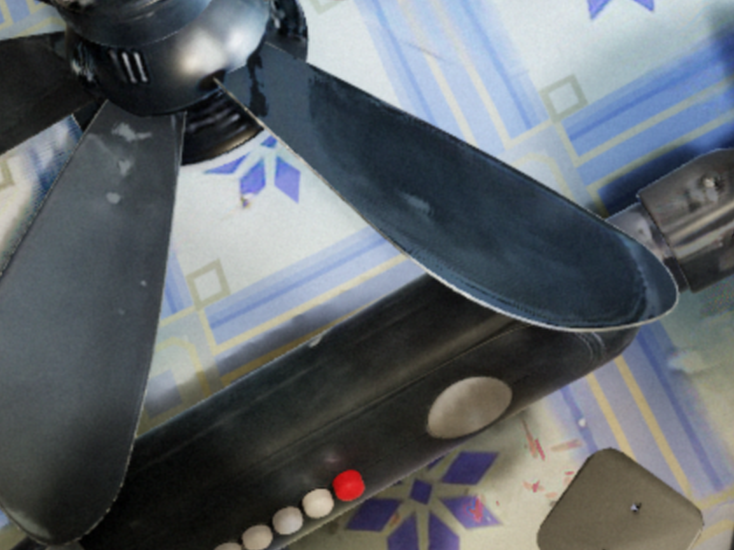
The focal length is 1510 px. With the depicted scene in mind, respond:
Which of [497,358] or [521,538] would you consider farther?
[521,538]

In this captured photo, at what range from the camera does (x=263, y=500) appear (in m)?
0.768

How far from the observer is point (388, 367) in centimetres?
75.3

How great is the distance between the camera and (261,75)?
2.681 feet

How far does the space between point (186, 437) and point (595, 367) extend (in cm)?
21.3

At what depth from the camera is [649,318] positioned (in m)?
0.711

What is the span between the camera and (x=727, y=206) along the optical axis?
74.1cm

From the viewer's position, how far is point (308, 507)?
772mm

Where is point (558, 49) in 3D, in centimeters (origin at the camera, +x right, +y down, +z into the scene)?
(11.1, -13.1, 87.4)

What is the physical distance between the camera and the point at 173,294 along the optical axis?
2.960ft

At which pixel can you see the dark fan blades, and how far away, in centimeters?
(205, 51), 81.2 centimeters

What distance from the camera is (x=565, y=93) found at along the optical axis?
866mm

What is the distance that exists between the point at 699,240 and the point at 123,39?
31.1 centimetres

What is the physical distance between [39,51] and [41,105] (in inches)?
1.24

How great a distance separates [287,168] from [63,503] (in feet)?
0.834

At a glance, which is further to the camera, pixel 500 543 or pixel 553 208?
pixel 500 543

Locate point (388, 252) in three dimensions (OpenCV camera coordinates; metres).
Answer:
(0.013, -0.013, 0.871)

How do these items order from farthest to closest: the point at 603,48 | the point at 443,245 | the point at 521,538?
the point at 603,48, the point at 521,538, the point at 443,245
